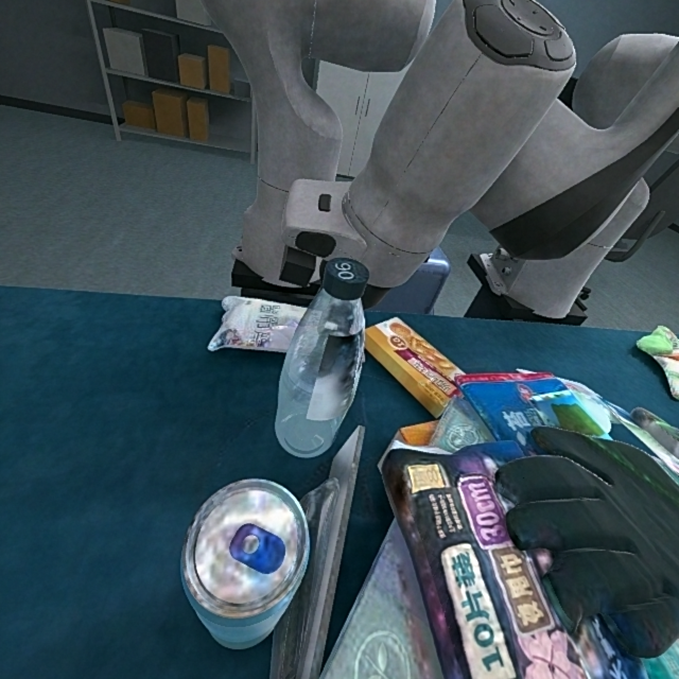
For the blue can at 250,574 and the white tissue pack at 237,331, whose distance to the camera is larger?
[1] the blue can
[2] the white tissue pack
2
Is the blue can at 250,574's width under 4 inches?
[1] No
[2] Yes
2
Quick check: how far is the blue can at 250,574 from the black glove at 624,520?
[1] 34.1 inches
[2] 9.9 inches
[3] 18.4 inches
2
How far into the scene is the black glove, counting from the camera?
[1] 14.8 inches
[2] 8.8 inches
2
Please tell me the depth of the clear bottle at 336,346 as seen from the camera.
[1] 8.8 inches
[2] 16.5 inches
1
